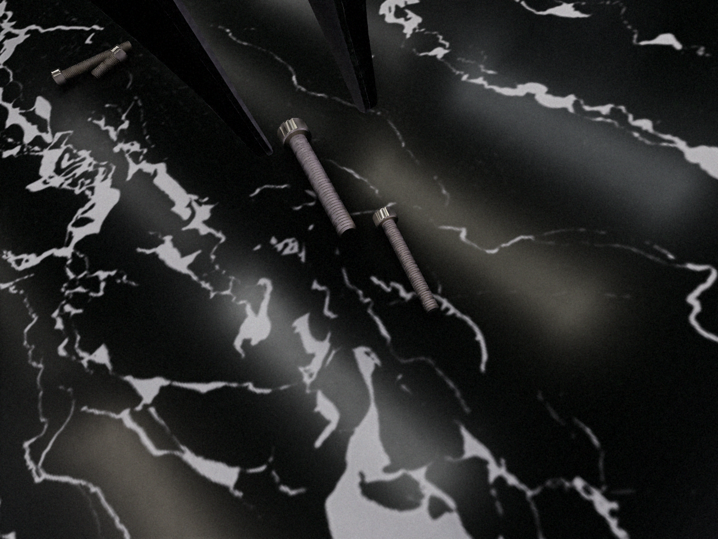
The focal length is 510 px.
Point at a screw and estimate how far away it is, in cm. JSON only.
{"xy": [292, 131], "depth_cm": 16.5}
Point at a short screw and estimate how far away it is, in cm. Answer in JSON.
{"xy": [99, 71], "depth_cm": 21.1}
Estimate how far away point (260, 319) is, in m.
0.148
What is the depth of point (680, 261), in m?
0.132
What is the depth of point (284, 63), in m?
0.196
